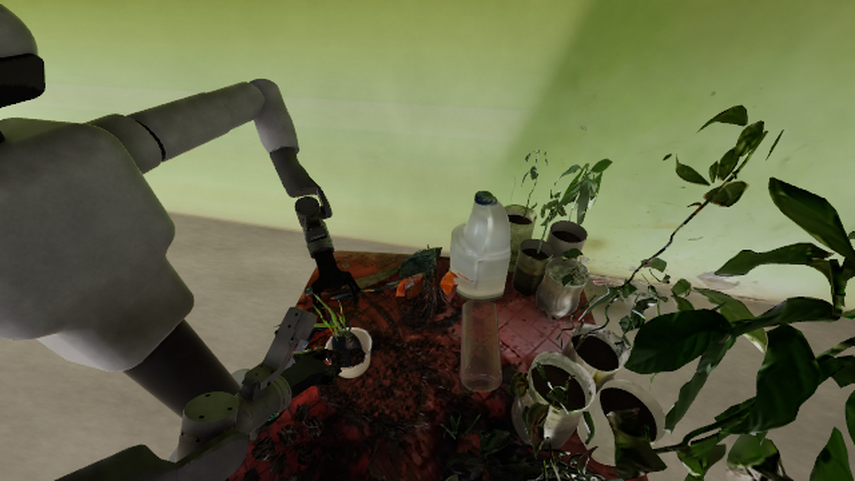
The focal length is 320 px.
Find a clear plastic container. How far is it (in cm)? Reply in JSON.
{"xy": [476, 310], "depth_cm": 74.9}
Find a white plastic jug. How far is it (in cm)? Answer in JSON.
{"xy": [468, 251], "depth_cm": 77.0}
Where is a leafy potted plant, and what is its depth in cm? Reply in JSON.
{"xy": [791, 352], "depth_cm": 23.0}
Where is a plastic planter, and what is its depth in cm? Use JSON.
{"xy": [595, 349], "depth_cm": 62.2}
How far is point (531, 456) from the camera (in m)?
0.581
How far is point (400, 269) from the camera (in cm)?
95.1
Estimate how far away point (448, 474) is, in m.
0.548
